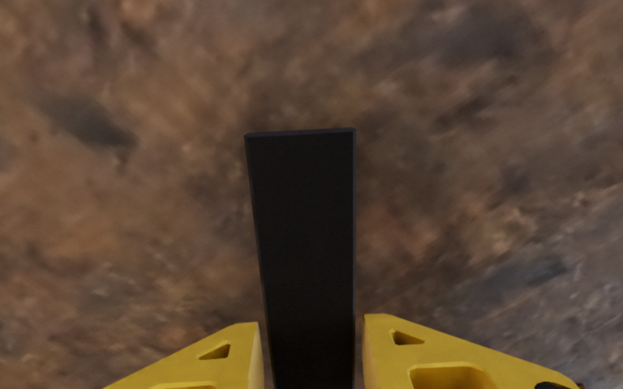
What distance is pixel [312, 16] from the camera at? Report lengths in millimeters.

around 84 mm

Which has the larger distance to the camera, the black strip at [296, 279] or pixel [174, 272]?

pixel [174, 272]

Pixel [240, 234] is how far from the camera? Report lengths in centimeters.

around 10.8 cm

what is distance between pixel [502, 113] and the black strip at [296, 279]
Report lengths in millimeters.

around 49 mm

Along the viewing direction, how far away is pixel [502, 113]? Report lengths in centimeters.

around 9.7 cm

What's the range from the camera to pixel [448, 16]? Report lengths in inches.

around 3.4 in

